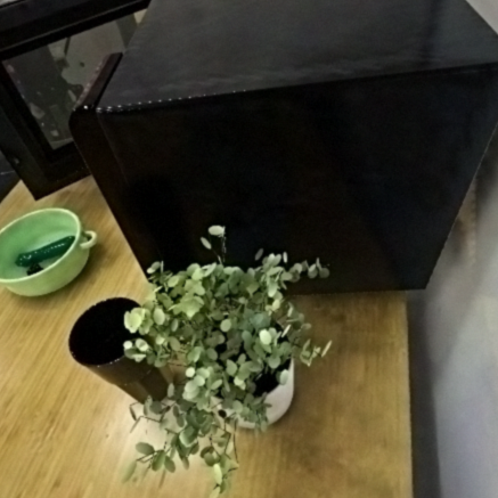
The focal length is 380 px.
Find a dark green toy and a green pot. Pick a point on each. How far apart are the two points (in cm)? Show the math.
Dark green toy: at (57, 249), depth: about 61.3 cm
Green pot: at (19, 236), depth: about 63.4 cm
Difference across the image: about 7.7 cm
Depth difference = 63.4 - 61.3 = 2.1 cm
Total distance = sqrt(difference across the image^2 + depth difference^2) = sqrt(7.7^2 + 2.1^2) = 8.0 cm
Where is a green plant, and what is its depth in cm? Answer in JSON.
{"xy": [220, 351], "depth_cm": 37.6}
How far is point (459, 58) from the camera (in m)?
0.271
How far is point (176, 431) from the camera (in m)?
0.426
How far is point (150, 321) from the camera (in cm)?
27.7
